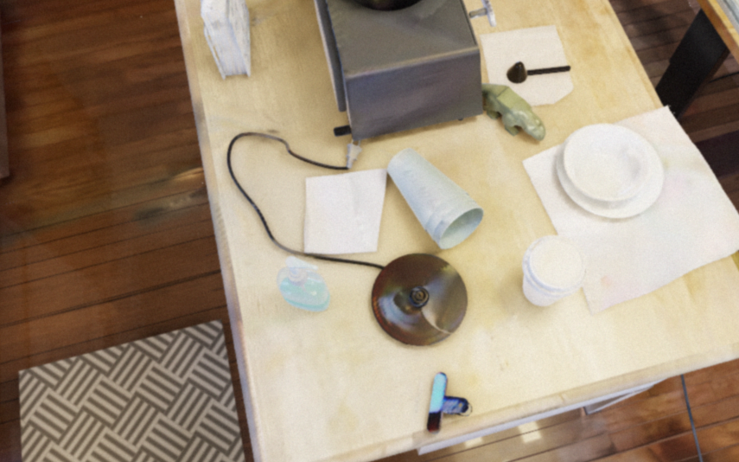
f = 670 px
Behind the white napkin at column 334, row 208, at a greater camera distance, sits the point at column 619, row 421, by 72.3 cm.
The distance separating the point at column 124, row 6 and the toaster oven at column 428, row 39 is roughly 185.6 cm.
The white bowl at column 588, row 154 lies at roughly 111.4 cm from the camera.
